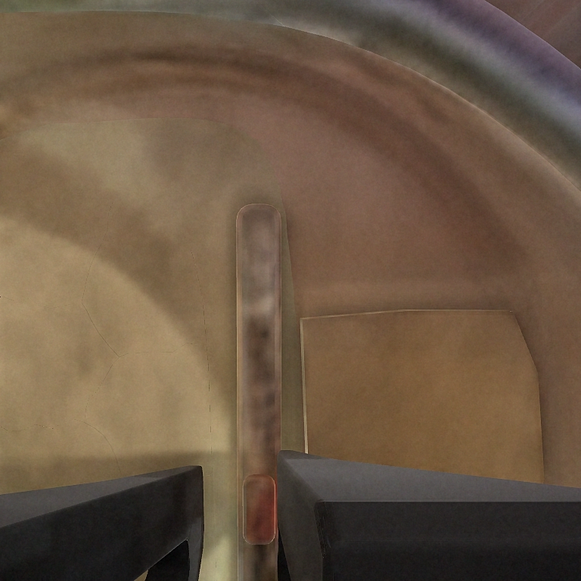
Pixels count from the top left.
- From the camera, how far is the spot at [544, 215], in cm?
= 9.0
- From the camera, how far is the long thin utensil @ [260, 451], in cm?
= 11.0
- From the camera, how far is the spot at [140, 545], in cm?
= 6.4
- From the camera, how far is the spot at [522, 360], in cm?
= 11.1
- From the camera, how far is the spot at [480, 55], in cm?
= 5.5
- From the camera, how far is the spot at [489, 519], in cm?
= 2.7
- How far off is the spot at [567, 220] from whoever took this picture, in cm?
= 8.3
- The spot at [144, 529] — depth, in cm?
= 6.6
